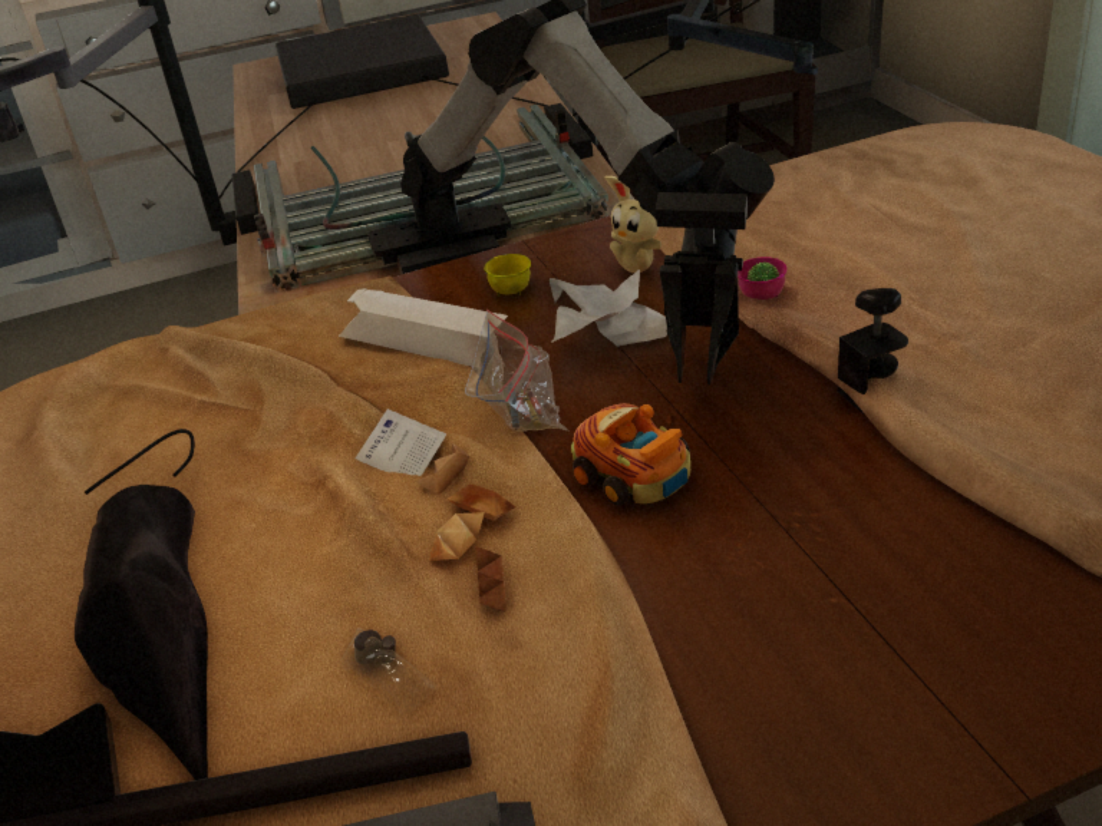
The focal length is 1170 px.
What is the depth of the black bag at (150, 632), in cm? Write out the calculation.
Actual span: about 10.8 cm
Edge pixels: (74, 632), (208, 632)
Span in the image = 208 - 74 = 134 px
Depth = focal length * actual span / span in the image = 1170 * 10.8 / 134 = 94.3 cm
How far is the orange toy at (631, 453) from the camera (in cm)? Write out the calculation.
Actual span: about 11.2 cm
Edge pixels: (574, 459), (688, 448)
Span in the image = sqrt((688 - 574)^2 + (459 - 448)^2) = 115 px
Depth = focal length * actual span / span in the image = 1170 * 11.2 / 115 = 113.9 cm
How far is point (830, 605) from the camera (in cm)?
99.1
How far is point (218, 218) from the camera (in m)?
1.971
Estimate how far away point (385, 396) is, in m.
1.307
